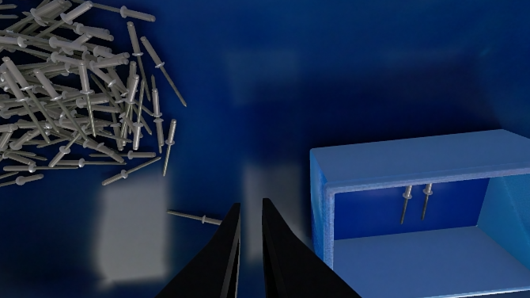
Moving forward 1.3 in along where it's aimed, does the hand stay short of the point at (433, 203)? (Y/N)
Y

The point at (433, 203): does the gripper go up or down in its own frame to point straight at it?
down

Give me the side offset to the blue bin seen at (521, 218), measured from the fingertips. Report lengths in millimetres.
184 mm right

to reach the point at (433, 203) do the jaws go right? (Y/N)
Y

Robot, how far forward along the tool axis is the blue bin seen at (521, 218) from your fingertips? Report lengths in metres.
about 0.028 m

